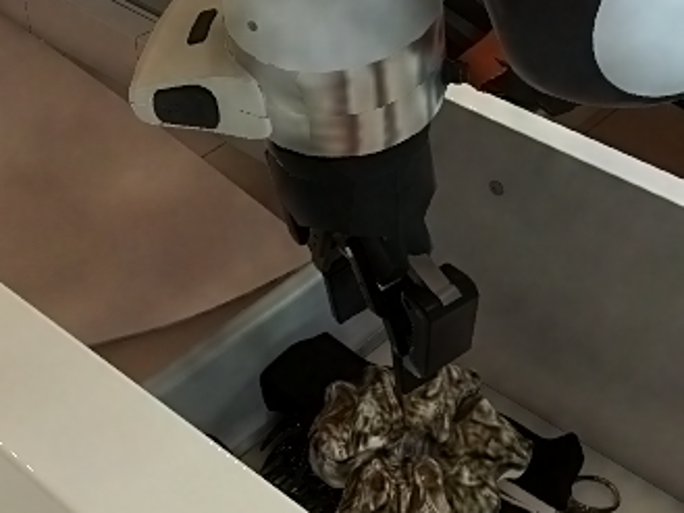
Is the patterned scrunchie seen at (x=375, y=418) in excess of 30 cm from the lens?
yes
Need depth of pixel (x=34, y=183) from the camera. In cm, please.
Pixel (x=34, y=183) sits about 199.8 cm away.
Which has the larger depth value, pixel (x=13, y=403) or pixel (x=520, y=449)?
That's pixel (x=520, y=449).
Estimate, in the real 3D scene, the distance from pixel (x=213, y=61) to pixel (x=520, y=449). In cm, please.
roughly 29.4 cm
How far is the patterned scrunchie seen at (x=375, y=418) to pixel (x=34, y=183), in cm?
About 138.8 cm, straight-line.
Tell me the distance from the viewpoint to pixel (x=267, y=441). In cm, please.
Looks like 76.8 cm.
Estimate how far from the lens pixel (x=524, y=140) is. In cm, please.
It's 69.3 cm away.
Is it pixel (x=213, y=61) or pixel (x=510, y=254) that's farther from the camera?
It would be pixel (x=510, y=254).
